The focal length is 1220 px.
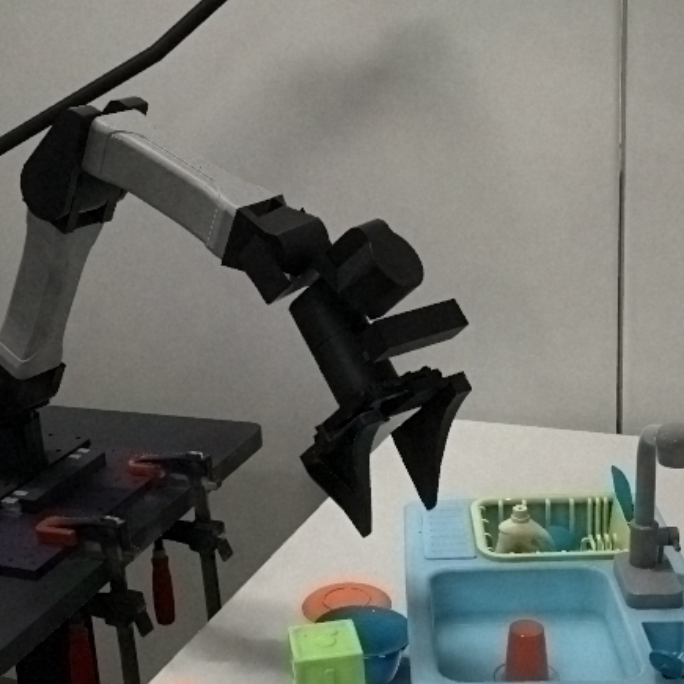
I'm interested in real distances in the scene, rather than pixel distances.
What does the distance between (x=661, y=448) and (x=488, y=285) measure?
78.6 cm

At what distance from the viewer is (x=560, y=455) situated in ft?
5.53

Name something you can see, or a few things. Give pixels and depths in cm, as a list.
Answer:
- yellow plate rack (604, 552): 119.0 cm
- grey toy faucet (647, 560): 113.3 cm
- light green block (335, 667): 94.0 cm

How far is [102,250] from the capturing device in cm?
199.9

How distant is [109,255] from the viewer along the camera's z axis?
2.00m

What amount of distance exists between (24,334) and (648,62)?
862mm

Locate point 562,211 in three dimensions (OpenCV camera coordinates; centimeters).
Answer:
(29.8, -17.7, 168.3)

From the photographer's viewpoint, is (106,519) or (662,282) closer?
(106,519)

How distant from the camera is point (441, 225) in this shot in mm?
1757

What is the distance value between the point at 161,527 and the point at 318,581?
0.20 metres

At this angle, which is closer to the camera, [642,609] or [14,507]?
[642,609]

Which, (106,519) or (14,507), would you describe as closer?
(106,519)

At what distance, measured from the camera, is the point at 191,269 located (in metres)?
1.94

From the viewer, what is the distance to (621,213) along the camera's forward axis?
65.06 inches

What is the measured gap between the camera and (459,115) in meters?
1.70

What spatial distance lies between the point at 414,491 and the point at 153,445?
1.145 ft

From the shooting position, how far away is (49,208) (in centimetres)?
115.6

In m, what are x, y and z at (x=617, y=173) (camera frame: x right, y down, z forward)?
(0.362, -0.222, 1.639)
